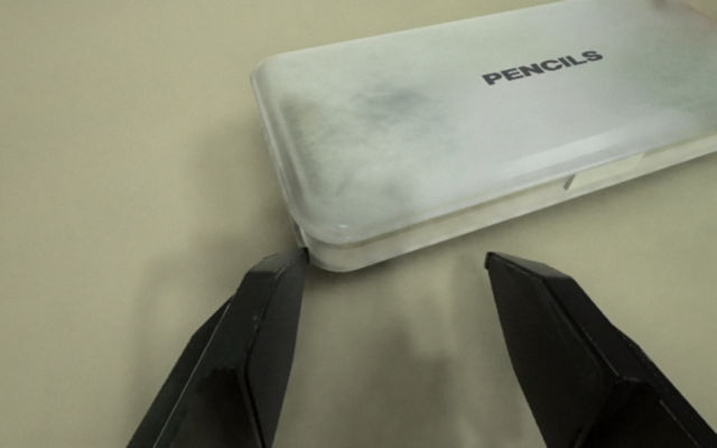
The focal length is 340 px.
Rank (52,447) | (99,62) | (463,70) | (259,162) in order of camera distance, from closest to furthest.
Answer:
1. (52,447)
2. (463,70)
3. (259,162)
4. (99,62)

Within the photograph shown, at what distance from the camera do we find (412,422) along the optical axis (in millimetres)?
97

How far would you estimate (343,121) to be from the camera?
0.11 m

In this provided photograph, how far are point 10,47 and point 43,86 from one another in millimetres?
45

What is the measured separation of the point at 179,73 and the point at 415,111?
13.3cm

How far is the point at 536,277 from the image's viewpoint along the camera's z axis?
0.249 ft

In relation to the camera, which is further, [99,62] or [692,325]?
[99,62]

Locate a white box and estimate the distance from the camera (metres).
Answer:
(596, 104), 0.115 metres

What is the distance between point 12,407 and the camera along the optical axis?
0.10 m

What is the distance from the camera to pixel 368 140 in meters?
0.10

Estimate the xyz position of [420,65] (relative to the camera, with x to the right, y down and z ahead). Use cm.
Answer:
(2.3, -5.8, 12.4)

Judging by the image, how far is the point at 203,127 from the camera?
15.5cm

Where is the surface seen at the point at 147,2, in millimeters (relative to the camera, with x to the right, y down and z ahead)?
(-129, -135, 208)

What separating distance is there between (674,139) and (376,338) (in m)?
0.12

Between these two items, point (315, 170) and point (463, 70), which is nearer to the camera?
point (315, 170)

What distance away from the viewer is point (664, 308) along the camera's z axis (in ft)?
0.38

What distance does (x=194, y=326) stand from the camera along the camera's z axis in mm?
110

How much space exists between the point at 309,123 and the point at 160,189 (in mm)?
73
